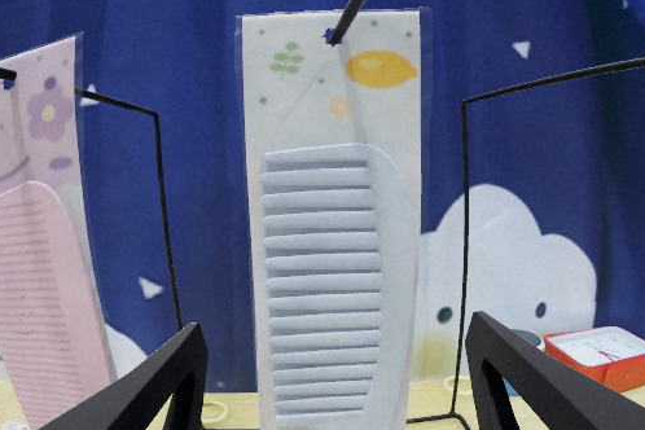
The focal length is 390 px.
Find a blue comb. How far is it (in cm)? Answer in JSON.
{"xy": [359, 349], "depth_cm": 13.8}
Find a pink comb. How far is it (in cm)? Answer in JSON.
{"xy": [42, 338], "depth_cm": 11.9}
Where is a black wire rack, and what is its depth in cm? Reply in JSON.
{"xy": [602, 70], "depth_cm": 11.7}
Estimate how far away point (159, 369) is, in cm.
8.5
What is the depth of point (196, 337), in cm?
11.1
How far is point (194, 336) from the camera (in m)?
0.110
